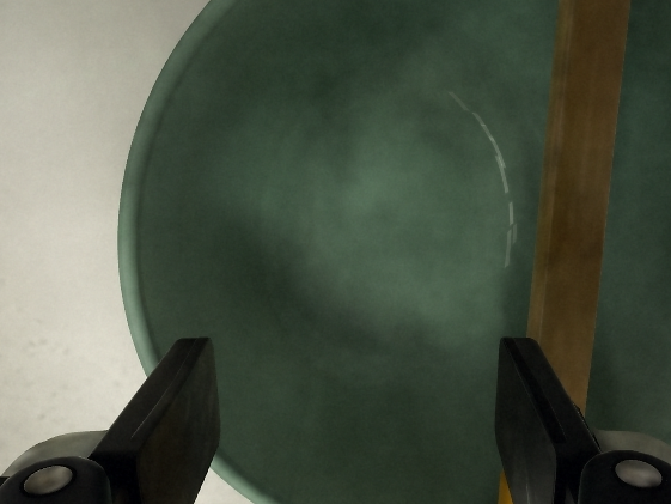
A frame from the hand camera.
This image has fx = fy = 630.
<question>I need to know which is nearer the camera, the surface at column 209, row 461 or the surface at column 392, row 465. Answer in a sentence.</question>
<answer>Looking at the surface at column 209, row 461 and the surface at column 392, row 465, the camera sits closer to the surface at column 209, row 461.</answer>
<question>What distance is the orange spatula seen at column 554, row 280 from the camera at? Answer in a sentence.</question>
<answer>The distance between the lens and the orange spatula seen at column 554, row 280 is 0.145 metres.</answer>
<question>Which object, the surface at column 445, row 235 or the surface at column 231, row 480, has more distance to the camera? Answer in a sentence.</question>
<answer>Of the surface at column 445, row 235 and the surface at column 231, row 480, the more distant from the viewpoint is the surface at column 445, row 235.</answer>
